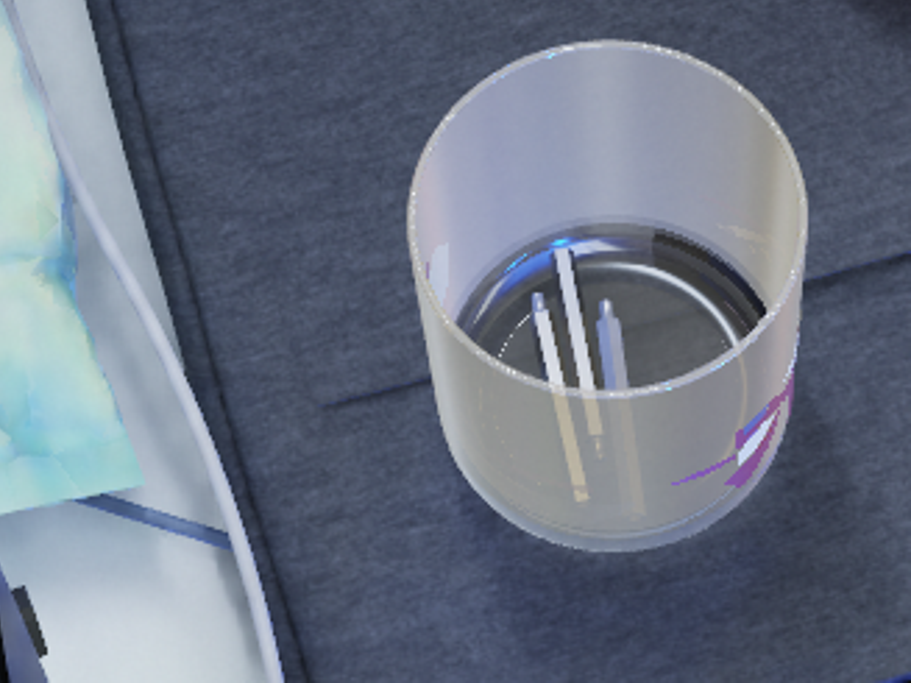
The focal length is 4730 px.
- object width the clear cup near [594, 140]: 8 centimetres.
- the clear cup near [594, 140] overall length: 11 centimetres.
